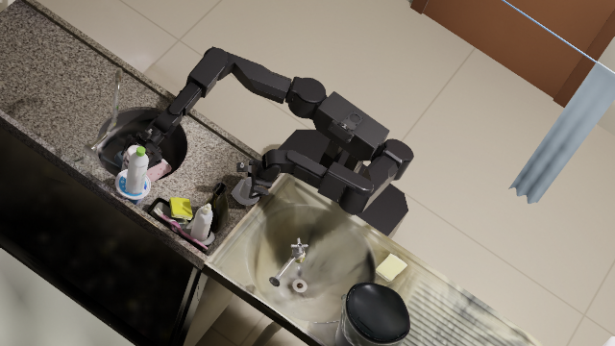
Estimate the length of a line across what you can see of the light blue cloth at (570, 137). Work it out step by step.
Real span ≈ 9.3 cm
Edges: (552, 125), (581, 144)
Apparent span = √((581 - 552)² + (144 - 125)²) = 35 px
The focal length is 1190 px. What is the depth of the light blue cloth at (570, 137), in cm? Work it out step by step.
Distance = focal length × real span / apparent span = 1190 × 9.3 / 35 = 316.2 cm
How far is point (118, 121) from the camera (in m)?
4.404
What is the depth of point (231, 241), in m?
4.135
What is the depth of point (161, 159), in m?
4.284
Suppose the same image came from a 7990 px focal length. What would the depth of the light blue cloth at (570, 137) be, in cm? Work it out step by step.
Distance = focal length × real span / apparent span = 7990 × 9.3 / 35 = 2123.1 cm
